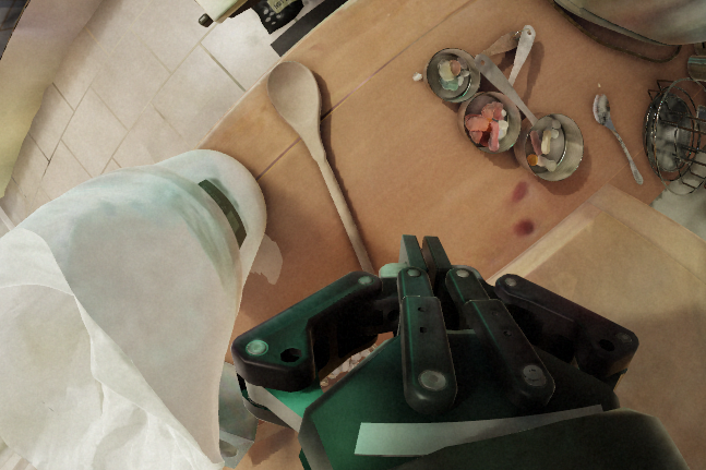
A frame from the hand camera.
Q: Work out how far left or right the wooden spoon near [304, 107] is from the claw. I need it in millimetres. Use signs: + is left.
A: 89
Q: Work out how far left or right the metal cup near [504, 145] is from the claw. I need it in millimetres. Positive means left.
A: -140
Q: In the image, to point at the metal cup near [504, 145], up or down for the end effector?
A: up
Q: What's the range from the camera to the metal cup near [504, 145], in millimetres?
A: 374
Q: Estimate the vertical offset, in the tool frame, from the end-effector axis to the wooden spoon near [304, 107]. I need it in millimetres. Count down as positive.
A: -62
